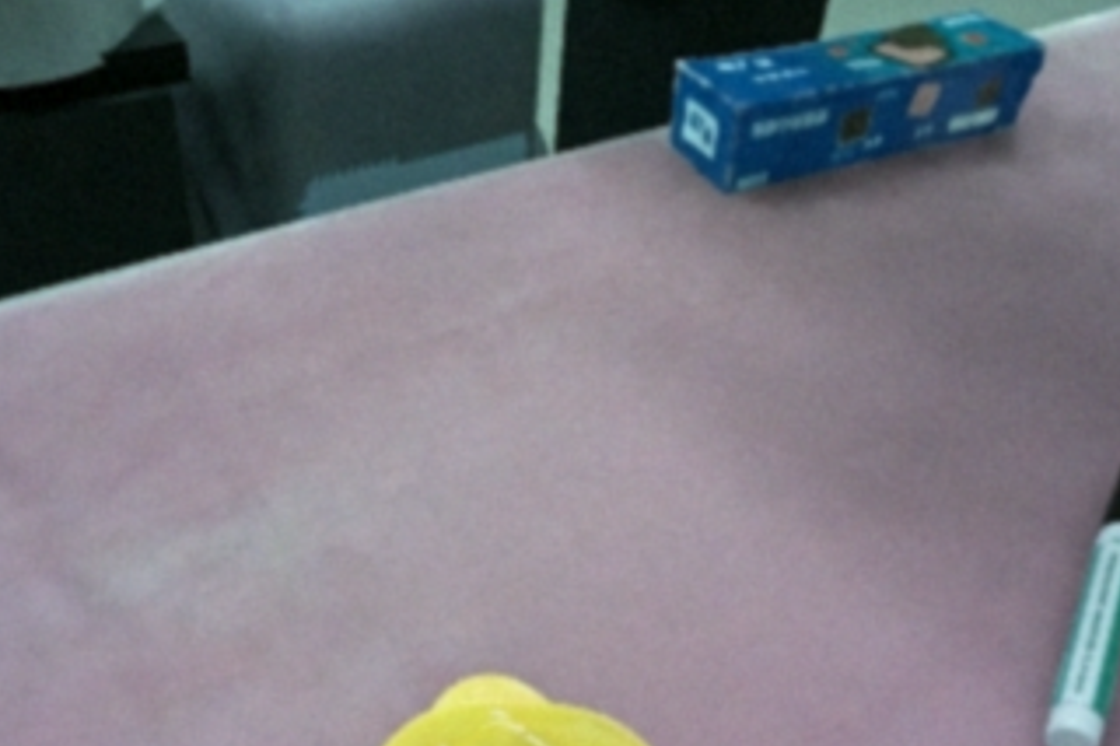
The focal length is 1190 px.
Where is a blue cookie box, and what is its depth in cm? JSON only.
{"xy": [817, 96], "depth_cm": 59.3}
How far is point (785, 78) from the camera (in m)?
0.60
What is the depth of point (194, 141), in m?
0.77
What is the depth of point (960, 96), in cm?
64.3
